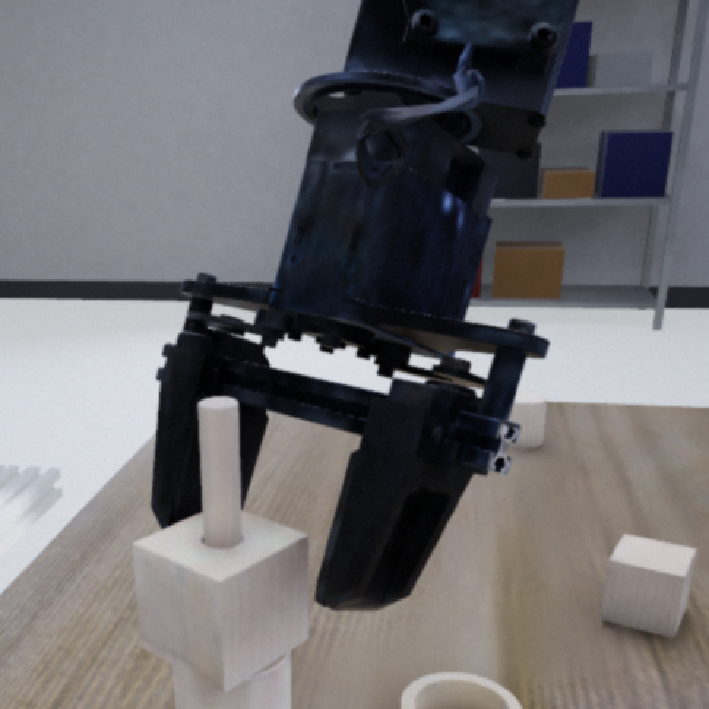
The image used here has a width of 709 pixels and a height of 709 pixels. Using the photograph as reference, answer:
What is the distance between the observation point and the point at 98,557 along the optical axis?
44.0 centimetres

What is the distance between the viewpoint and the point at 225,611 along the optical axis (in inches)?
7.44

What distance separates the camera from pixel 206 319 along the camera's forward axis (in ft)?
0.70

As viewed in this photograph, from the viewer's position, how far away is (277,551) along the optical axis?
201 millimetres

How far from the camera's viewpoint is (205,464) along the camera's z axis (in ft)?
0.64

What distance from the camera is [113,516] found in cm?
48.8

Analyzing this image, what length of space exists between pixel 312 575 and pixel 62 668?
0.436 ft

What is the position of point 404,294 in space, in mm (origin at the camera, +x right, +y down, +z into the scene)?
(10, -13, 213)

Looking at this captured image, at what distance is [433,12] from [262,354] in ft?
0.29

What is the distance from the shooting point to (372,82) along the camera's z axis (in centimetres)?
20.0

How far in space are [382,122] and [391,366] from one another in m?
0.06

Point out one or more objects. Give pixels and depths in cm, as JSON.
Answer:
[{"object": "light wooden cube", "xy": [221, 626], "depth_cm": 18.9}, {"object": "light wooden ring", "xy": [456, 693], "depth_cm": 32.9}, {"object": "thin wooden rod", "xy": [221, 430], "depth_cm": 19.2}]

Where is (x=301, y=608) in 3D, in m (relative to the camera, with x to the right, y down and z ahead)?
(-0.013, 0.062, 0.212)

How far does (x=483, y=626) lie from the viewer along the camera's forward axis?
0.39 m

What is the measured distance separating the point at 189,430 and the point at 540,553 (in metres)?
0.29
